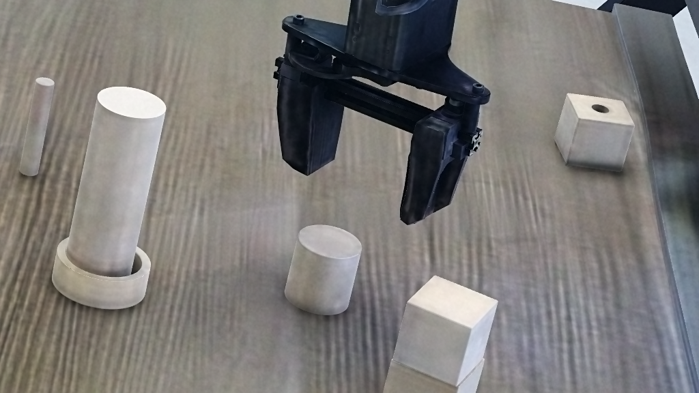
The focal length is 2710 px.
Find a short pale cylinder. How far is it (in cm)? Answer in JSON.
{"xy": [330, 254], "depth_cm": 116.8}
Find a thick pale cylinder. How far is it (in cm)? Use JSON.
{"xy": [117, 178], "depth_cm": 112.1}
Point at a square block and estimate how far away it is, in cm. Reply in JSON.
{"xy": [597, 137], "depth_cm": 136.9}
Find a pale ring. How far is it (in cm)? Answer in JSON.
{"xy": [85, 288], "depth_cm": 113.8}
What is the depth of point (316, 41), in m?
1.17
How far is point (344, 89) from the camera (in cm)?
117.2
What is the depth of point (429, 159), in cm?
114.9
